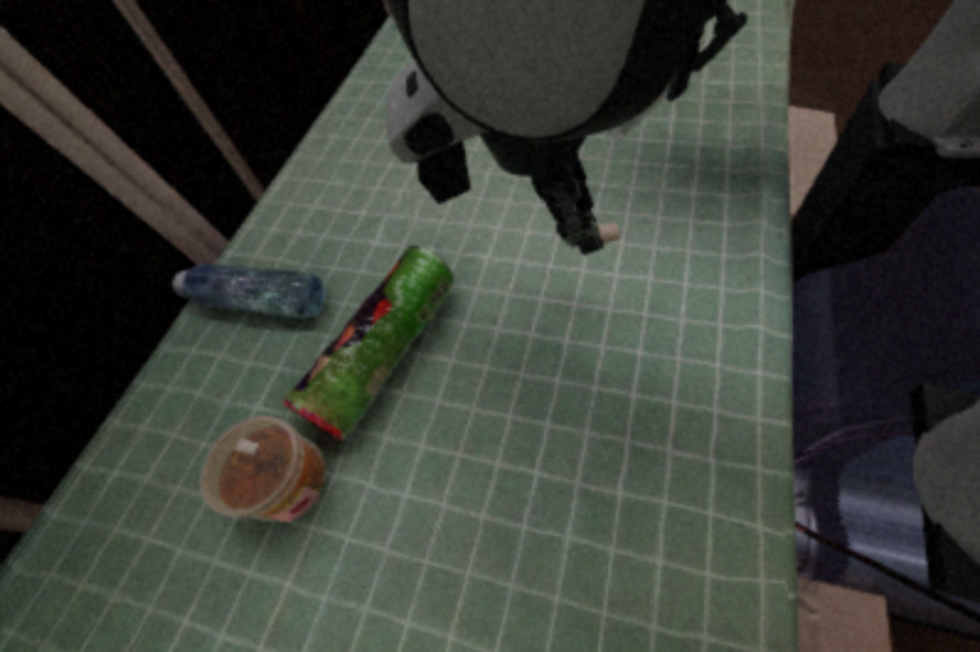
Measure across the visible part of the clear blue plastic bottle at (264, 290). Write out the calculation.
True size ≈ 16.0 cm
Edges: (182, 281), (324, 297)
Size in the image = √((324 − 182)² + (297 − 281)²) = 143 px
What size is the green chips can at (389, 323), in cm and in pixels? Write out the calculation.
True size ≈ 19.6 cm
Edges: (317, 415), (440, 261)
Size in the image = √((440 − 317)² + (415 − 261)²) = 197 px
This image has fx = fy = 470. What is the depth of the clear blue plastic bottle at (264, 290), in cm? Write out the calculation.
Distance from the camera = focal length × true size / size in the image = 470 × 16.0 / 143 = 52.6 cm
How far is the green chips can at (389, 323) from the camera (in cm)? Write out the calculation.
Distance from the camera = focal length × true size / size in the image = 470 × 19.6 / 197 = 46.8 cm
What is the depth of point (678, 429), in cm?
44.2
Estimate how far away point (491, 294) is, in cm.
54.2
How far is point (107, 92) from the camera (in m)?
0.68
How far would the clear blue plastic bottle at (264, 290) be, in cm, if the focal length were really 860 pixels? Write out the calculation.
Distance from the camera = focal length × true size / size in the image = 860 × 16.0 / 143 = 96.2 cm
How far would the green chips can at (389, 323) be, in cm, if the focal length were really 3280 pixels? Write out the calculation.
Distance from the camera = focal length × true size / size in the image = 3280 × 19.6 / 197 = 326.3 cm
